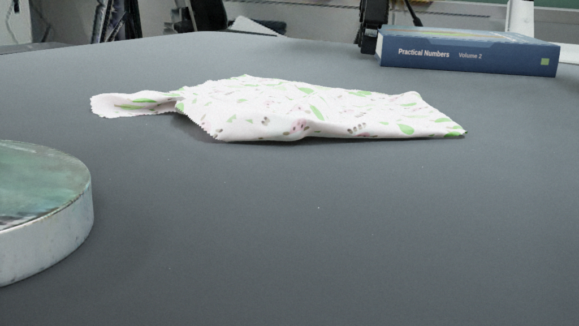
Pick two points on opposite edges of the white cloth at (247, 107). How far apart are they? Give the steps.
Actual size: about 29.5 cm
Opposite edges: (91, 110), (429, 104)
Size in the image = sqrt((429 - 91)^2 + (110 - 104)^2) = 338 px
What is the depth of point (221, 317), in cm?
20.9
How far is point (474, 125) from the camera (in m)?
0.520
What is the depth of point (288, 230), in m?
0.283
